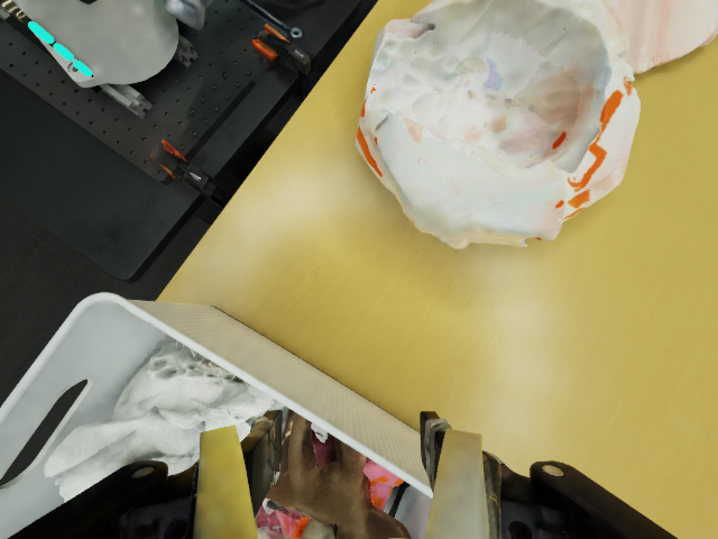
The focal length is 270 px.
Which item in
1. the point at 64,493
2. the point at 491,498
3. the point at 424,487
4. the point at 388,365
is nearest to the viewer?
the point at 491,498

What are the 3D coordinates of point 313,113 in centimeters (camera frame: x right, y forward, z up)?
(-6.6, 39.9, 22.7)

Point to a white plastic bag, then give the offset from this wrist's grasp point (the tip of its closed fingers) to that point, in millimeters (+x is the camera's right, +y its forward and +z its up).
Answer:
(457, 162), offset (97, 131, 177)

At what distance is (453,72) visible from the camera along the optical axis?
1.146 ft

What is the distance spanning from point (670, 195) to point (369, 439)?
1.794 feet

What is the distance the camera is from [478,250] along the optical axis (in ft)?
1.26

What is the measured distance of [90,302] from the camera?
8.01 inches

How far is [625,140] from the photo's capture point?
31.2cm

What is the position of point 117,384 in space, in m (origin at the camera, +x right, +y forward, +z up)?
(-0.253, 0.285, -0.120)

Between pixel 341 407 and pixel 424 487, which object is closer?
pixel 424 487

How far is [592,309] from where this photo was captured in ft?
1.25

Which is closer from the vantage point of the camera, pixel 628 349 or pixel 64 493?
pixel 64 493

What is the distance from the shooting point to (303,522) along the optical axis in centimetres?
28.7

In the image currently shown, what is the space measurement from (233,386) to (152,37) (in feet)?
1.48

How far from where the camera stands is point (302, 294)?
36.8cm

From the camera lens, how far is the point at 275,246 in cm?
37.4

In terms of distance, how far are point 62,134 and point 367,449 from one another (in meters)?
0.59

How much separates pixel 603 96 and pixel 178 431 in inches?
22.22
